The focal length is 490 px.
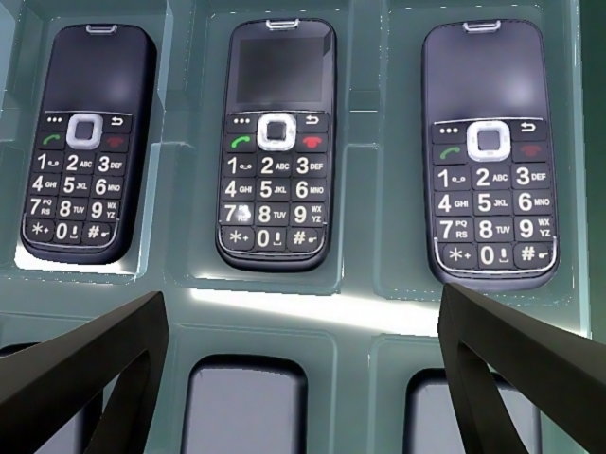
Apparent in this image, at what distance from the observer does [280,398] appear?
20.2cm

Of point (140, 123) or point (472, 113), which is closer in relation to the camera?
point (472, 113)

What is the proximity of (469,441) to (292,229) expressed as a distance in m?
0.13

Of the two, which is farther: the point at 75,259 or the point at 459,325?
the point at 75,259

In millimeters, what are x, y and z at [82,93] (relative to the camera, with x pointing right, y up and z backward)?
(-108, 66, -240)

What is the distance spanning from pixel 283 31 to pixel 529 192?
133mm

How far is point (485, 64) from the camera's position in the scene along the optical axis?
216 millimetres

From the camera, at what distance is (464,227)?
20.4 cm

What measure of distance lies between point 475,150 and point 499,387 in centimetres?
9.7

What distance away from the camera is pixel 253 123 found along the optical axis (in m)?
0.22

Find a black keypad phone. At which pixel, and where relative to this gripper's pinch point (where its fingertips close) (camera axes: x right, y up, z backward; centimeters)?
[259, 170], offset (-1.9, 4.5, -10.2)

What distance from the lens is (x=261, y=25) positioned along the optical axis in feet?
0.77

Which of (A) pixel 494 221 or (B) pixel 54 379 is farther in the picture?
(A) pixel 494 221

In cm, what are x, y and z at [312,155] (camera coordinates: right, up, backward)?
(0.4, 3.2, -21.8)

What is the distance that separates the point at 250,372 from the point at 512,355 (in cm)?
14.4

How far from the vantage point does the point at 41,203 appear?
0.760 ft

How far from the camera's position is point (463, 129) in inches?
8.31

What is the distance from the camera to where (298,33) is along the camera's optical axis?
0.23 meters
